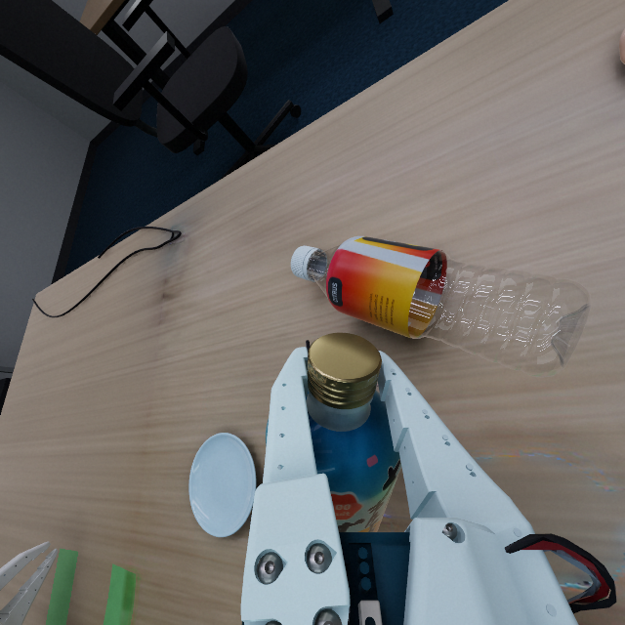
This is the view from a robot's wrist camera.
left or right of the jaws: the plastic bottle at (479,295)

right

can u tell if the small white saucer plate at (225,488) is left or right of gripper

left

how much further forward from the gripper tips to the plastic bottle at (479,295)
Give it in millimeters.

50

